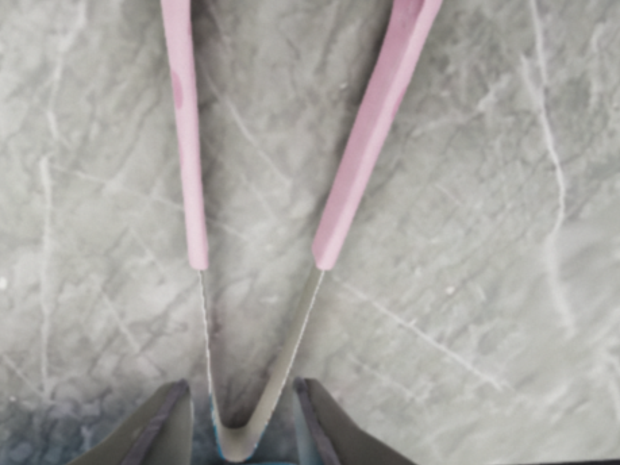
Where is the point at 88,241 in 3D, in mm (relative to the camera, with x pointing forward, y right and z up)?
(212, -72, -3)

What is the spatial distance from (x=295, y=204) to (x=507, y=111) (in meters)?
0.073

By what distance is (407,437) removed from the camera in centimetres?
27.2

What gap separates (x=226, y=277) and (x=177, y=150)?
0.158ft

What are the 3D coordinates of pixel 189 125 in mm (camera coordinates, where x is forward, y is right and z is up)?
(175, -32, 29)

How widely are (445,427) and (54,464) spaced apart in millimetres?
154

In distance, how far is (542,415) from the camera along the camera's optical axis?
0.909ft

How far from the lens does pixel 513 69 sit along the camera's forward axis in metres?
0.207

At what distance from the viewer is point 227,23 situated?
0.616 ft

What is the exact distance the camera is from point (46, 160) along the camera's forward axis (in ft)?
0.647

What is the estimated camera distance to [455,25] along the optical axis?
0.198 metres

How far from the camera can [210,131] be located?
201mm

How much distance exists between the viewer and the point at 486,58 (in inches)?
8.05

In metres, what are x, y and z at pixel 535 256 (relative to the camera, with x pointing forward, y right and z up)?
(0.240, 0.079, -0.008)

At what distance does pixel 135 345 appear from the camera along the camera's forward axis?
23.2 centimetres
